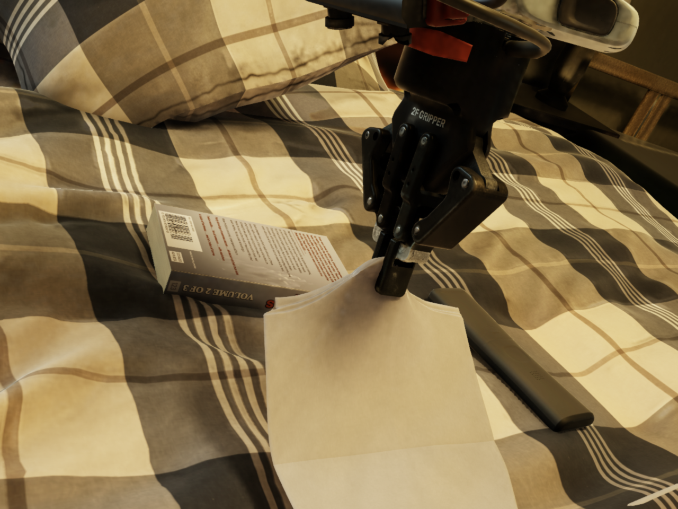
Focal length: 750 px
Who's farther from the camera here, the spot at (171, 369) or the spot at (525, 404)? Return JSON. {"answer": "spot at (525, 404)"}
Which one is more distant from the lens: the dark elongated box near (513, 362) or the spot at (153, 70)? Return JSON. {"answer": "spot at (153, 70)"}
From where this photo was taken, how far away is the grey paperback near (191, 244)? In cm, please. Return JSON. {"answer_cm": 61}
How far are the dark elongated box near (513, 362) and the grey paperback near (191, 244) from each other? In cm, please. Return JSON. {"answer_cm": 30}
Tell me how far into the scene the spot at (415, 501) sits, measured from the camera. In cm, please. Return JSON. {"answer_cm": 45}
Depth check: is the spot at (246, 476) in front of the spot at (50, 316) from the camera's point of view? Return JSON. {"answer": true}
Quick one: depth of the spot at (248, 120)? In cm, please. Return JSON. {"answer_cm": 95}
